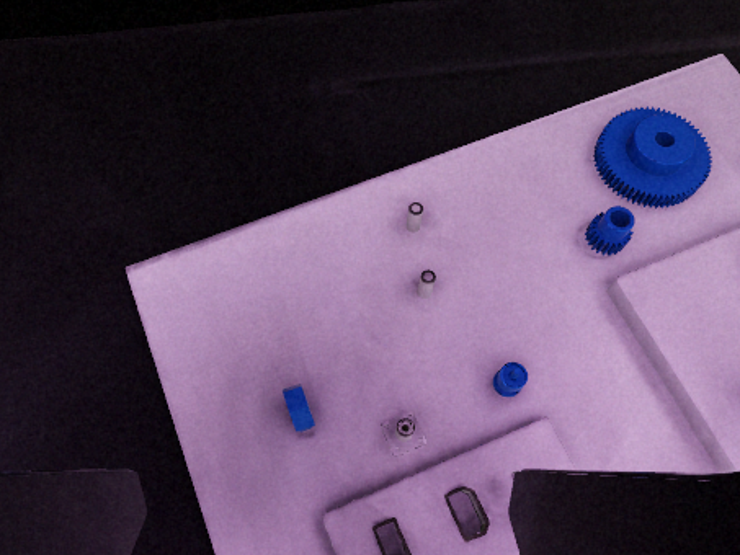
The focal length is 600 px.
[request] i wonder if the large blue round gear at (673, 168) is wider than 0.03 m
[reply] yes
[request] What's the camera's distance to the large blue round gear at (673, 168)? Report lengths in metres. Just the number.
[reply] 0.32
